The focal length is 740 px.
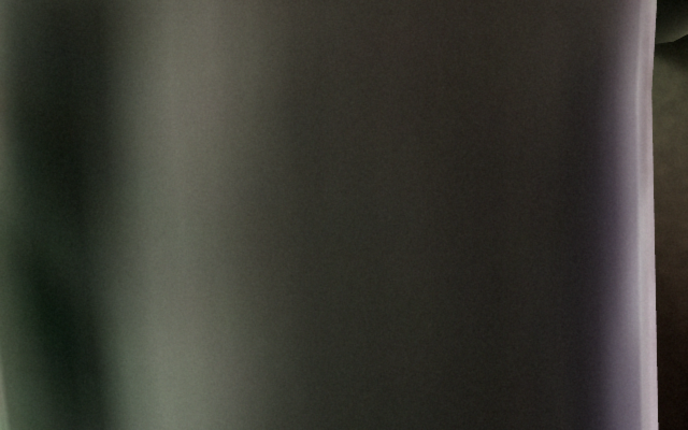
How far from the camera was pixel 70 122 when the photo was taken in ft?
0.16

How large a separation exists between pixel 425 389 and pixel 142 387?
0.75 inches

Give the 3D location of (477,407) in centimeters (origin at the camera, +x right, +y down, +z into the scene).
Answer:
(0.9, 1.3, 5.1)

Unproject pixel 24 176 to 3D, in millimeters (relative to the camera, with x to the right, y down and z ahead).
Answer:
(-23, -3, 52)

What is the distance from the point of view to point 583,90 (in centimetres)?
5.2

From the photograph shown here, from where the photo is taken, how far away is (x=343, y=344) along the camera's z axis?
4.8 centimetres

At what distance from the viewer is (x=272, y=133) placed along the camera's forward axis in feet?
0.15

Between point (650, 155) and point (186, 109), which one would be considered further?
point (650, 155)

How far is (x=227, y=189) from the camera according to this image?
0.05 metres

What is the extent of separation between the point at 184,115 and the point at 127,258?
10 mm

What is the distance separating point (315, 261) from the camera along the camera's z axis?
0.05 meters

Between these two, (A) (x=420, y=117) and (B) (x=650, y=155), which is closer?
(A) (x=420, y=117)

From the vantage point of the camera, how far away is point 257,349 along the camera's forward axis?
48 mm

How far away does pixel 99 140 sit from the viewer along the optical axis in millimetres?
48

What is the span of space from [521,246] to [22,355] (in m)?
0.04

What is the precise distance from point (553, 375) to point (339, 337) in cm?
1.6

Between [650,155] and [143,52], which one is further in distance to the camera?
[650,155]

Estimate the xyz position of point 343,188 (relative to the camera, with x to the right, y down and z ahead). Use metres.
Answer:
(0.000, -0.002, 0.046)

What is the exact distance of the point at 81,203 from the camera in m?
0.05
